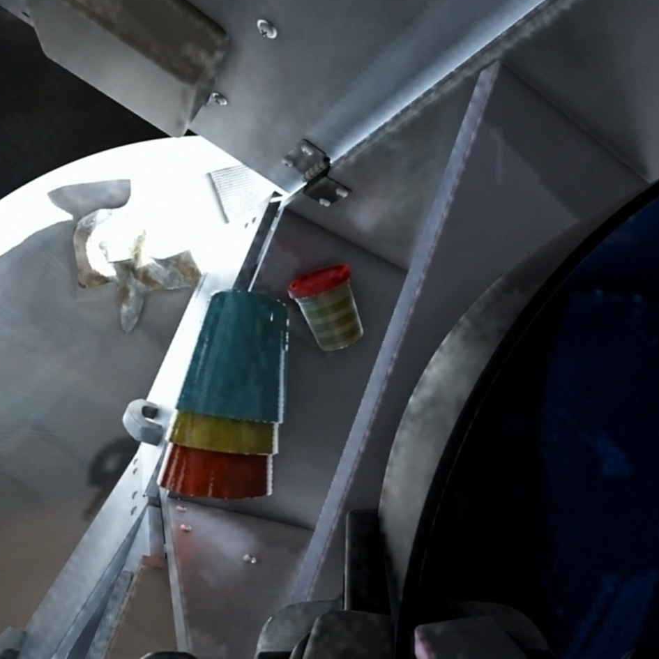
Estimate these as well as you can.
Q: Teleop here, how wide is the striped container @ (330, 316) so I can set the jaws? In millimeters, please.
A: 38 mm.
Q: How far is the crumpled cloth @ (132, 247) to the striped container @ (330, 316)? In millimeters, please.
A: 377 mm.
